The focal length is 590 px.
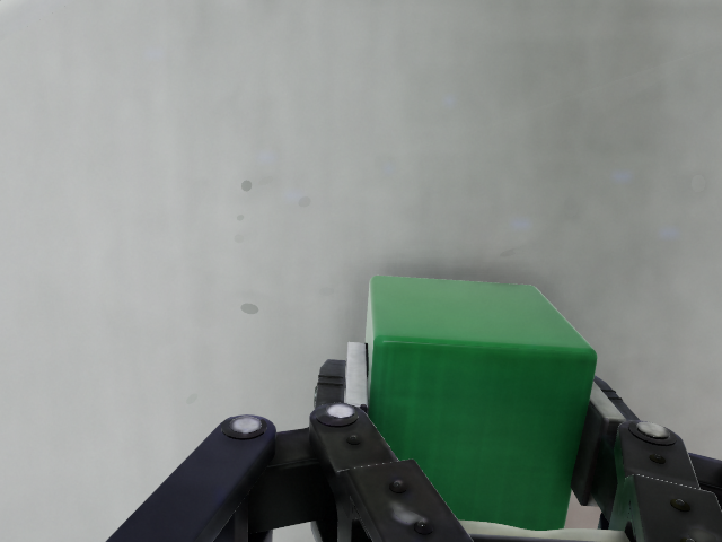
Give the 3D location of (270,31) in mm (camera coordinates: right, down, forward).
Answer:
(-27, -71, 173)

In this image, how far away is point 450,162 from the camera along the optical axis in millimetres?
185

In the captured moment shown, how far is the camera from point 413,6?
6.77 inches

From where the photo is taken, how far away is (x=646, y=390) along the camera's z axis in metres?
0.208

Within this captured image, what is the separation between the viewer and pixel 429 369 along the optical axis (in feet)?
0.431

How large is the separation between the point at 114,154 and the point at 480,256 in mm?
121

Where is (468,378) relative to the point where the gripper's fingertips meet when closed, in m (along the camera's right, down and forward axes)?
(-0.002, -0.006, -0.036)

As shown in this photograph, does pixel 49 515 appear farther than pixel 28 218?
Yes

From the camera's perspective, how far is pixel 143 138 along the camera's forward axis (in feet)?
0.592

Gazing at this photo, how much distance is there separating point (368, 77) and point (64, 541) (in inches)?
8.02

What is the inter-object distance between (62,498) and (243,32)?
179mm

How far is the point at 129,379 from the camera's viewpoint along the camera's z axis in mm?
203

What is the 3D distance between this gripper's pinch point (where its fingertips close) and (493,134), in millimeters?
74

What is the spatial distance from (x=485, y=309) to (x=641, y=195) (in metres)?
0.075

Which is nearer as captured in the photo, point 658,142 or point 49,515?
point 658,142

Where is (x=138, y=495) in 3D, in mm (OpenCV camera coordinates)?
(-83, 83, 216)

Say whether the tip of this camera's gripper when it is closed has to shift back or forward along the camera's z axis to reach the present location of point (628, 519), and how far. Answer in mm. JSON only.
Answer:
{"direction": "back", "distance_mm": 72}

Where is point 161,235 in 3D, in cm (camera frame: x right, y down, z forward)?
(-6.5, -1.2, 18.9)

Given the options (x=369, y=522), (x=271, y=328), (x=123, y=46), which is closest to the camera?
(x=369, y=522)

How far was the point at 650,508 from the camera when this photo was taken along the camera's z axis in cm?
9.0

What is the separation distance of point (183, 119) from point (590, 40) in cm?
12.4

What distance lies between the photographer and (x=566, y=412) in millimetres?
134

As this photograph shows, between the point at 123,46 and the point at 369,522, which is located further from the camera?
the point at 123,46

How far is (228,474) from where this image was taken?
0.098 metres

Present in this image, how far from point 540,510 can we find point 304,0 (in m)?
0.151

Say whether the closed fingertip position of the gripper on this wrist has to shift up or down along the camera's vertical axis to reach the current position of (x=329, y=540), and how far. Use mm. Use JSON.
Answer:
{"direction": "down", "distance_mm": 23}

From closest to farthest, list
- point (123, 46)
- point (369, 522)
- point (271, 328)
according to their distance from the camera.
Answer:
point (369, 522)
point (123, 46)
point (271, 328)
